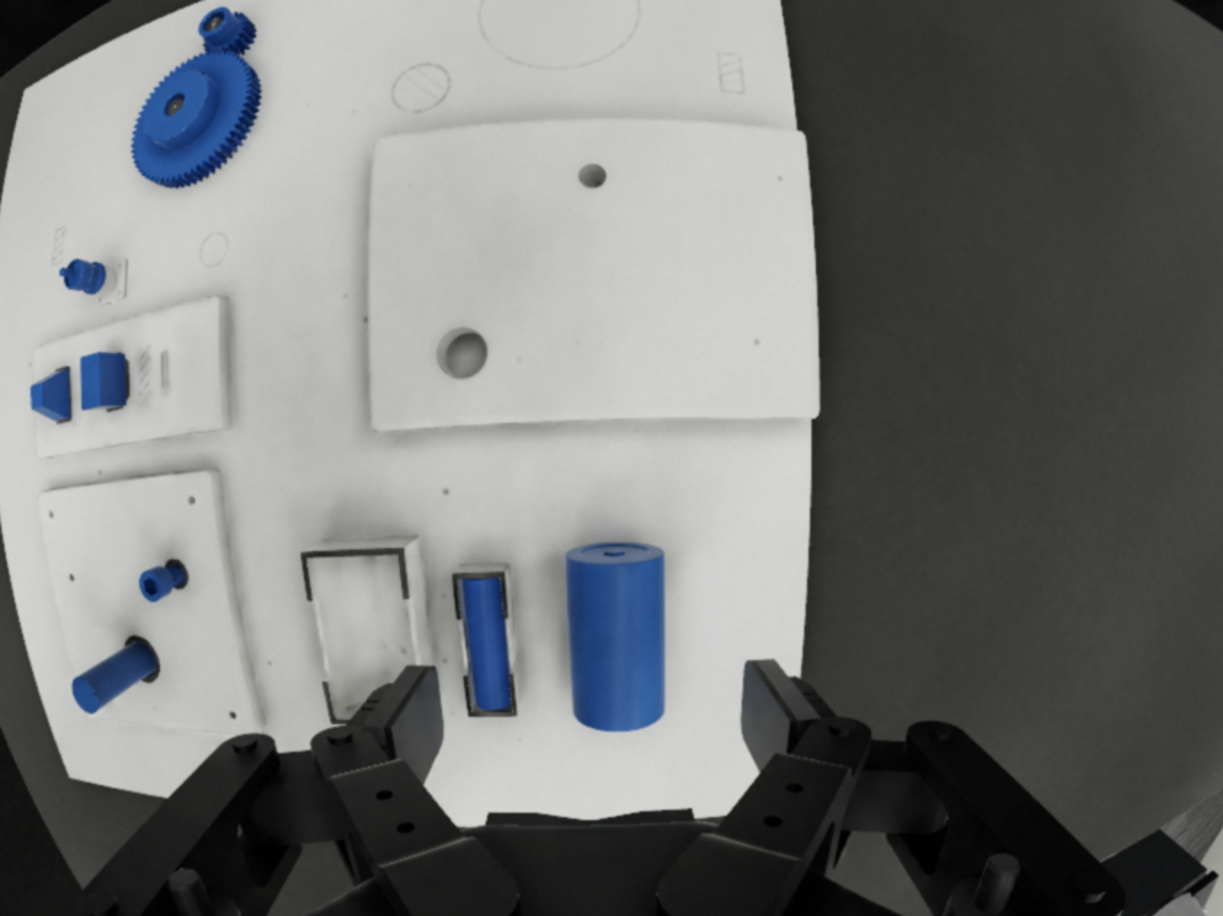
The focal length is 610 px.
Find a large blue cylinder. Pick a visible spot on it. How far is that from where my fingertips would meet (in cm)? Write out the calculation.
Where the fingertips would meet: at (591, 695), depth ≈ 15.2 cm
Large blue cylinder: at (612, 631), depth ≈ 18.9 cm
Forward = object depth - fingertip depth = 18.9 - 15.2 = 3.7 cm
Right of the fingertips ≈ 0.5 cm
Down from the fingertips ≈ -1.1 cm
Total distance = √(forward² + right² + down²) = √(3.7² + 0.5² + (-1.1)²) = 3.9 cm
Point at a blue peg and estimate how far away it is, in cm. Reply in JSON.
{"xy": [89, 695], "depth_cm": 16.6}
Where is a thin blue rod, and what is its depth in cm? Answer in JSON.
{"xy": [484, 653], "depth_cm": 20.7}
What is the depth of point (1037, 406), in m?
0.221
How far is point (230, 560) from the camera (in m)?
0.206
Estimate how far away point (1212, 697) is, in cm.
27.2
